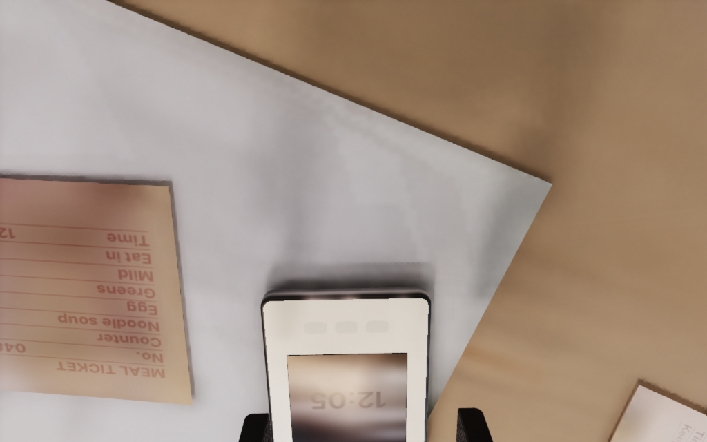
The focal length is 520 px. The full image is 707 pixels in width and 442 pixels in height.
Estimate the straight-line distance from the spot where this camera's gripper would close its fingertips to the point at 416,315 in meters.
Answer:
0.046

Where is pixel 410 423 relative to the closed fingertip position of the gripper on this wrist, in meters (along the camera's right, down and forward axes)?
(0.019, 0.008, 0.032)

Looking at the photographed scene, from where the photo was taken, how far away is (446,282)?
197 millimetres

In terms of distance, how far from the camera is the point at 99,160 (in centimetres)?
18.1

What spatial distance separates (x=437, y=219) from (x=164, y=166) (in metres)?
0.098

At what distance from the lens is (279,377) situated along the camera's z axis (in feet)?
0.655

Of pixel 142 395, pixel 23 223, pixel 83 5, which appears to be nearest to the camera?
pixel 83 5

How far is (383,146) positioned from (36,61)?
0.384 feet

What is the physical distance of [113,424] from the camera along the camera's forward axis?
21.6cm

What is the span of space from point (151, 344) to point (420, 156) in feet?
0.410

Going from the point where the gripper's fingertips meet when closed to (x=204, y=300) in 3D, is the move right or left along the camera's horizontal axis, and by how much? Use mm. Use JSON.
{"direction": "left", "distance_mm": 60}

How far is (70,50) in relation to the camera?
0.169m

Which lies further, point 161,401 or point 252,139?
point 161,401

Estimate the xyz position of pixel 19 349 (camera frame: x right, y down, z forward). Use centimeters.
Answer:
(-12.9, 5.0, 20.1)

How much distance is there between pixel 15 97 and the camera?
0.173 metres

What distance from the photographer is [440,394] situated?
21.3cm

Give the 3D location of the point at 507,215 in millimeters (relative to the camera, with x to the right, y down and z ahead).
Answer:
(56, -2, 188)

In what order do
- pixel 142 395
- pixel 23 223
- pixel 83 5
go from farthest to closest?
pixel 142 395 > pixel 23 223 > pixel 83 5

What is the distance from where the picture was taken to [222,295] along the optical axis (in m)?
0.197

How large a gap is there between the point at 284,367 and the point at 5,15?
0.495 feet

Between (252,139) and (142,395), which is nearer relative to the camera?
(252,139)

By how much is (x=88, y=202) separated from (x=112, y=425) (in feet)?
0.321

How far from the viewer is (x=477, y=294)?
0.198 meters

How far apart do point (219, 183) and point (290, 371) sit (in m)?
0.076

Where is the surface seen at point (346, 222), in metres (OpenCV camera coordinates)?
(-0.003, 0.000, 0.189)
